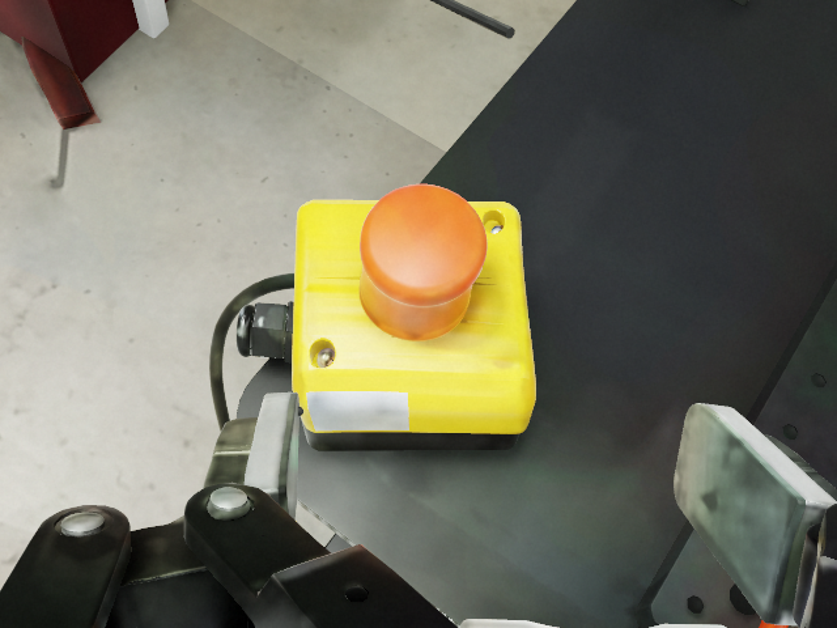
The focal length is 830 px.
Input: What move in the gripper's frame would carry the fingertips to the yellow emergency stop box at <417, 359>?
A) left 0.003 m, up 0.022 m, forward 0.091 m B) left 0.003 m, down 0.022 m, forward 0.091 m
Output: B
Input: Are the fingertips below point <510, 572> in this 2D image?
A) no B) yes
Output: A
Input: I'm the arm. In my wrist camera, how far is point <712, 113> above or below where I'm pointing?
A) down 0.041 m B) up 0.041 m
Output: B
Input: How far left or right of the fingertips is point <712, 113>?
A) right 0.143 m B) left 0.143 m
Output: A
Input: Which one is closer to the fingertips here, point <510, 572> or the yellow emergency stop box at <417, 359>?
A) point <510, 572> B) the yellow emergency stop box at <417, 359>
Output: B
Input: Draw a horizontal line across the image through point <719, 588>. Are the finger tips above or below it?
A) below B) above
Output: B
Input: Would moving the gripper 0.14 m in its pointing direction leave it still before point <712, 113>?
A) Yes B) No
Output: A
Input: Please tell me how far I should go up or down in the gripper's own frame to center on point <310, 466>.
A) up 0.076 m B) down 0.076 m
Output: B
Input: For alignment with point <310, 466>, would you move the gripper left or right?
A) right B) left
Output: B
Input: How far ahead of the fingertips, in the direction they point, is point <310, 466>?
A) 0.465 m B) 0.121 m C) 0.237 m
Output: B
